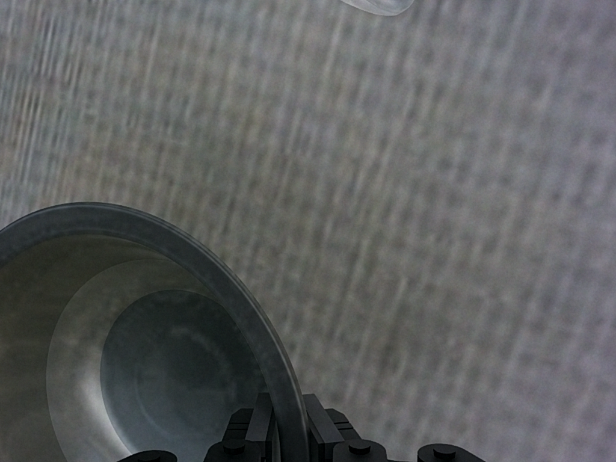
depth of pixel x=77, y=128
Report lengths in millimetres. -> 275 mm
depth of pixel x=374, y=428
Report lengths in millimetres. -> 238 mm
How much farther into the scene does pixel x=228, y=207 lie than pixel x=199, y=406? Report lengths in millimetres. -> 36 mm
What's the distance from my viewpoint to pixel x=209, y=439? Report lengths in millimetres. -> 216 mm
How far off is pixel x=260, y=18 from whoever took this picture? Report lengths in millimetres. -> 241 mm
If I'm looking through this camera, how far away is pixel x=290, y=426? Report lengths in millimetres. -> 153 mm
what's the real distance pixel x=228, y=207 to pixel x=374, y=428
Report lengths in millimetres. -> 107 mm
